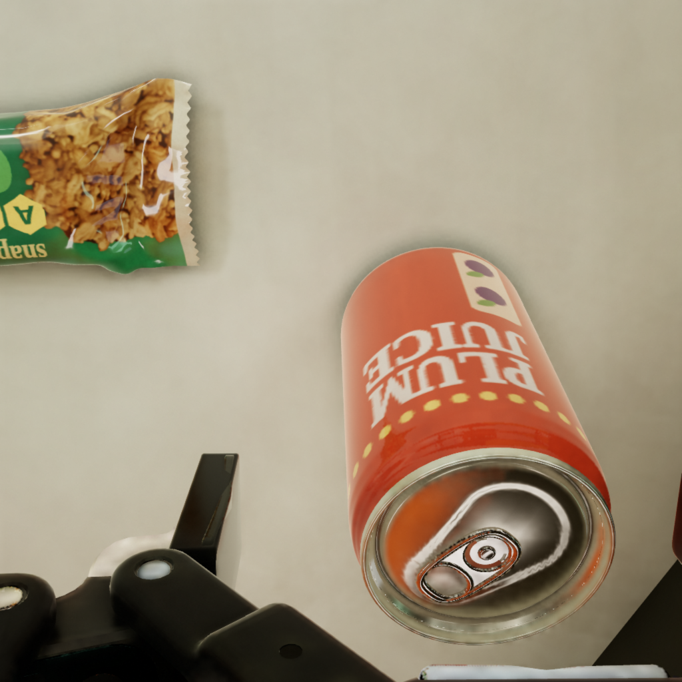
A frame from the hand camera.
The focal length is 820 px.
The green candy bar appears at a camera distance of 21.2 cm.
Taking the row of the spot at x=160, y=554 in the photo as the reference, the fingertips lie above it.
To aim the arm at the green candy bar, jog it 9.1 cm to the left and 5.5 cm up.
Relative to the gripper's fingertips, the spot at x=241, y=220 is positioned 5.0 cm to the left, 3.9 cm up and 8.8 cm forward.
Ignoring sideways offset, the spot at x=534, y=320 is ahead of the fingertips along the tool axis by 9.4 cm.
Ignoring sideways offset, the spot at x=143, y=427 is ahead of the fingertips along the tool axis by 10.3 cm.
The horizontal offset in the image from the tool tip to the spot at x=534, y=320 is 4.2 cm to the right.
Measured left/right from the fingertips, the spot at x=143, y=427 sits 8.7 cm to the left.
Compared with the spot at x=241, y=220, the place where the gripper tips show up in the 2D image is lower.
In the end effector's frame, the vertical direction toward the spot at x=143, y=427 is down.
